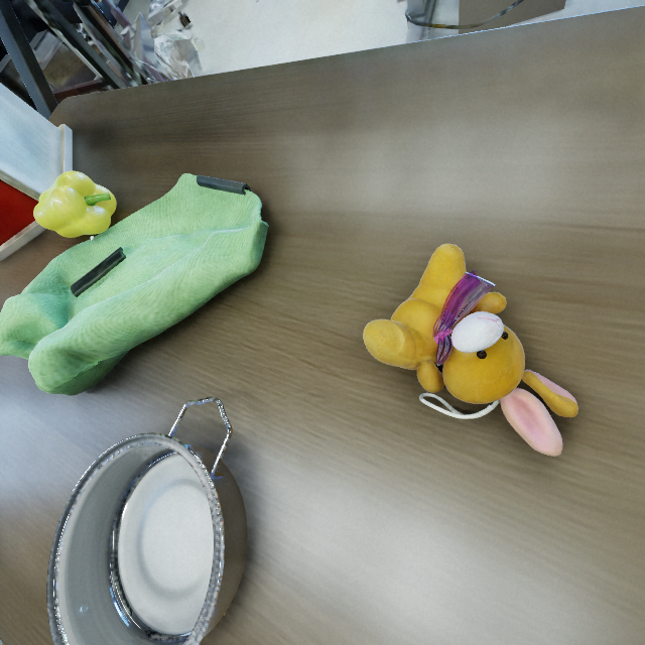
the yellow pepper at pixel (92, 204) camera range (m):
0.273
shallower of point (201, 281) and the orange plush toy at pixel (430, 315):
orange plush toy at pixel (430, 315)
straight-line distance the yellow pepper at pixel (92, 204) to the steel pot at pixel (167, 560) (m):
0.270
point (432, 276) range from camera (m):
0.142
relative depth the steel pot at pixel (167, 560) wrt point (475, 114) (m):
-0.029
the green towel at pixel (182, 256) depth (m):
0.215
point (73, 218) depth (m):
0.264
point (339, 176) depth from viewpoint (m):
0.219
